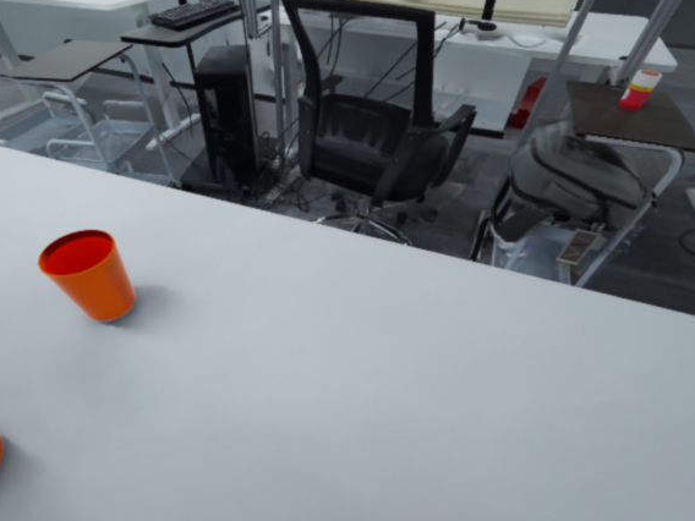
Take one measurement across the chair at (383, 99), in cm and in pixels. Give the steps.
Real size ≈ 53.1 cm
Edge pixels: (372, 2), (395, 206)
Size in the image = √((395 - 372)² + (206 - 2)²) = 205 px
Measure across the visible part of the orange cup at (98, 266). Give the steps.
Real size ≈ 6.8 cm
Edge pixels: (68, 297), (117, 249)
Size in the image = √((117 - 68)² + (297 - 249)²) = 69 px
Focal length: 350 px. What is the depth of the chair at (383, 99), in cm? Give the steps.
Depth = focal length × real size / size in the image = 350 × 53.1 / 205 = 90.7 cm
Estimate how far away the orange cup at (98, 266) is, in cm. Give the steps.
Depth = focal length × real size / size in the image = 350 × 6.8 / 69 = 34.5 cm
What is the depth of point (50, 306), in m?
0.40
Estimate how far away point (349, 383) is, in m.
0.33
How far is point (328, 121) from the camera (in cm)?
111.7
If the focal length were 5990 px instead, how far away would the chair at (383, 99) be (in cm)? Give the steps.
Depth = focal length × real size / size in the image = 5990 × 53.1 / 205 = 1551.6 cm
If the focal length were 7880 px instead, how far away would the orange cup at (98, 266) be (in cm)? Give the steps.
Depth = focal length × real size / size in the image = 7880 × 6.8 / 69 = 776.6 cm
